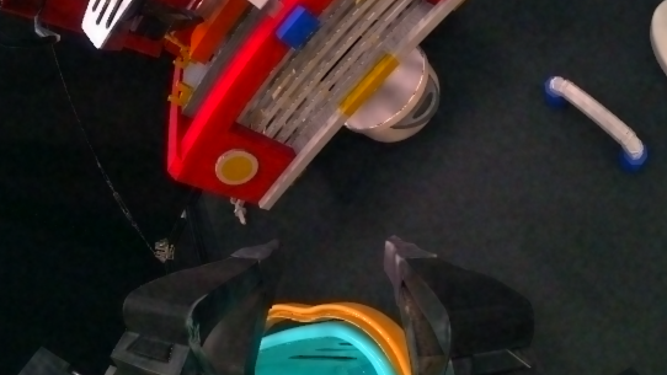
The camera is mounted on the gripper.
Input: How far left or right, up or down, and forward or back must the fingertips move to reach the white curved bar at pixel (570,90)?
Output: Right: 7.2 in, up: 2.9 in and forward: 3.6 in.
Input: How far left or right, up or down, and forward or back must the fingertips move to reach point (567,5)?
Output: Right: 9.5 in, up: 6.7 in and forward: 6.8 in.
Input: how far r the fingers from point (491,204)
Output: 6.8 in.
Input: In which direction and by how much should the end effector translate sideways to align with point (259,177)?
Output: Left: 3.2 in.
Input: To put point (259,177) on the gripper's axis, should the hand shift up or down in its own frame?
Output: Down.
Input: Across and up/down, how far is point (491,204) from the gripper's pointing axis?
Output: Right: 5.1 in and down: 1.3 in.
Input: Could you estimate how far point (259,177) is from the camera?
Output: 10.5 in.
